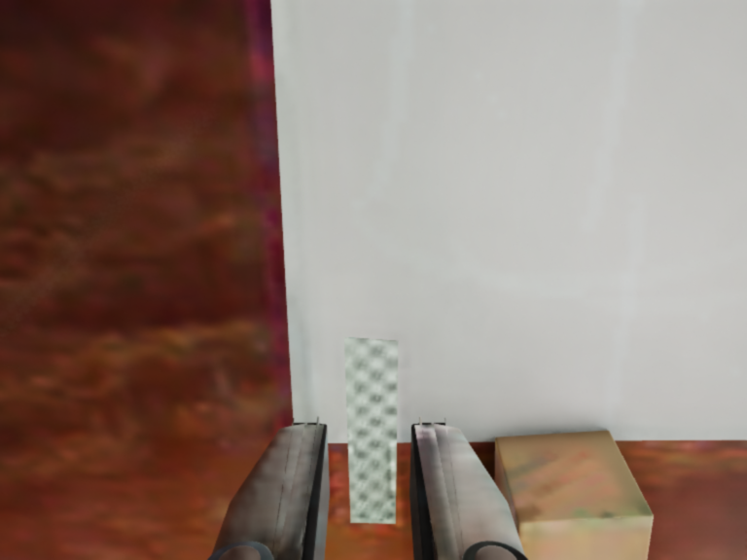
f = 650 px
- shift to point the gripper at pixel 108,149 (centimeters; use signs: + is right and down): (-6, -5)
- L/R offset from the gripper to pixel 597,366 (centimeters; count right as positive): 6
- fingertip move to pixel 297,87 (centimeters; count right and down and forward as positive): (-1, -7, 3)
- TCP approach offset of pixel 108,149 (centimeters): 3
